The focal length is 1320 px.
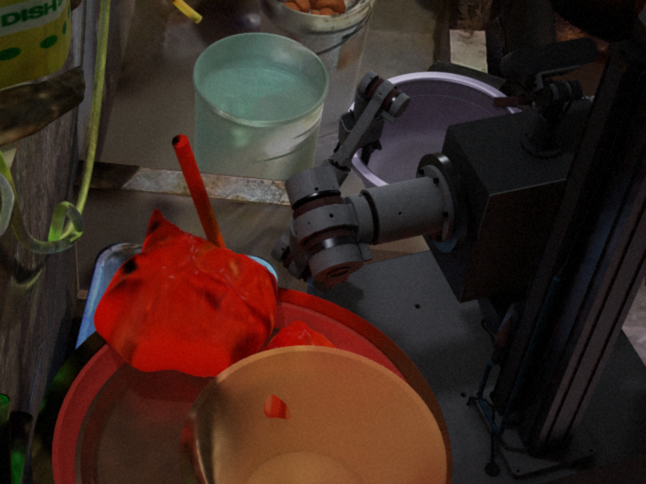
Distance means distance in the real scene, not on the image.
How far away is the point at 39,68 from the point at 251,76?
1077 mm

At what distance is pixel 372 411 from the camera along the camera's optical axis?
188.9 cm

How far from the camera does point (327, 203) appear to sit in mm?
2092

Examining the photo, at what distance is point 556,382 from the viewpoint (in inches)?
86.61

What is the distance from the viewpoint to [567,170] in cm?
213.2

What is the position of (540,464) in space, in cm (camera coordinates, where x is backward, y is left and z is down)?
(-234.9, -38.8, 39.7)

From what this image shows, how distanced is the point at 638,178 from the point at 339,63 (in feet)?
4.693

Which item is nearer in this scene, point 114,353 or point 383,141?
point 114,353

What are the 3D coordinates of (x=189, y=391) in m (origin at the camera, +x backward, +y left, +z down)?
(-2.000, 0.203, 0.227)

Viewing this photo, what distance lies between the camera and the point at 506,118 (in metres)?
2.202

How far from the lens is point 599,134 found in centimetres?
185.2

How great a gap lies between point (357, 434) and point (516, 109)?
1136mm

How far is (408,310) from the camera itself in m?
2.572

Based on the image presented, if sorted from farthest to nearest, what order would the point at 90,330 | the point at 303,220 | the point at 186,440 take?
1. the point at 90,330
2. the point at 303,220
3. the point at 186,440

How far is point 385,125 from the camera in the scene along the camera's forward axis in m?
2.926

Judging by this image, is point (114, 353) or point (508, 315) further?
point (508, 315)

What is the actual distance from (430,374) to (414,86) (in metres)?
0.728
